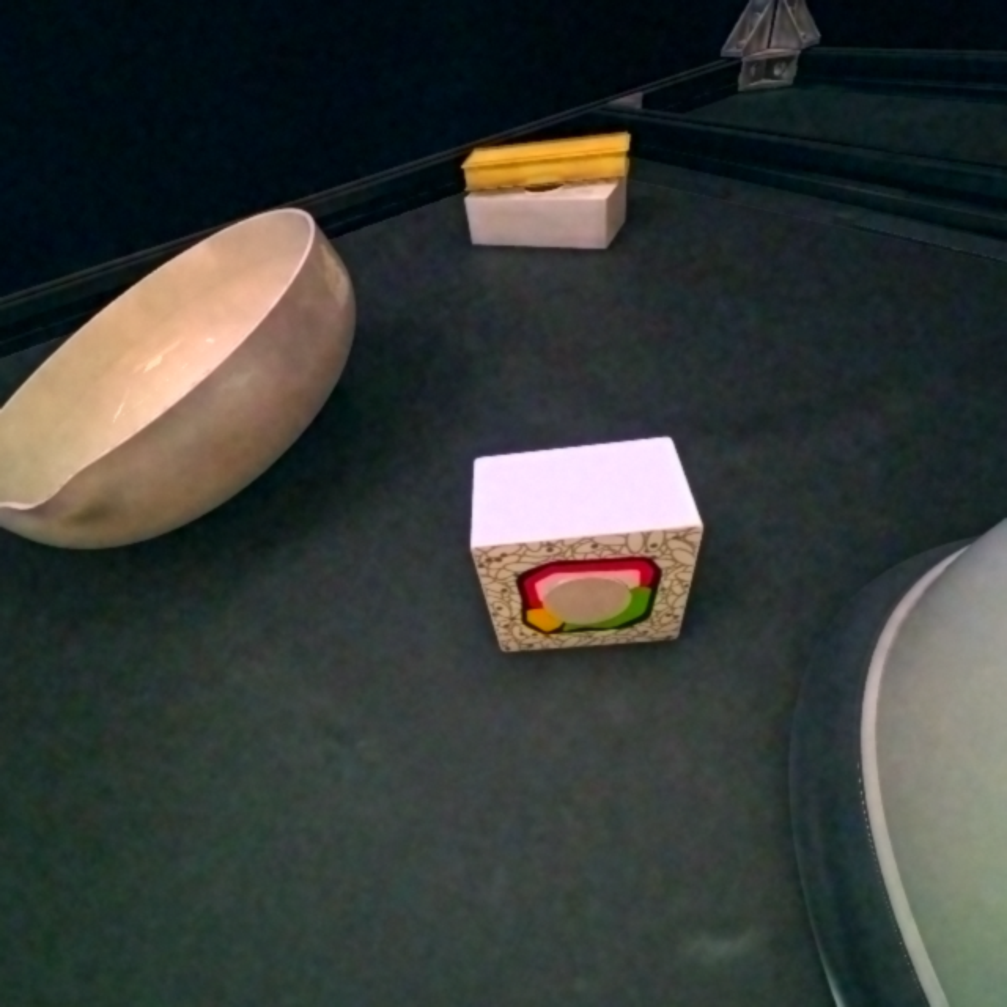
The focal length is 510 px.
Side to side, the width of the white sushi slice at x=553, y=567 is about 0.04 m.
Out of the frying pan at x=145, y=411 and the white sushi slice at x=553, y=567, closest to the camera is the white sushi slice.
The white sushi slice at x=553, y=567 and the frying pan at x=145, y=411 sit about 0.17 m from each other.
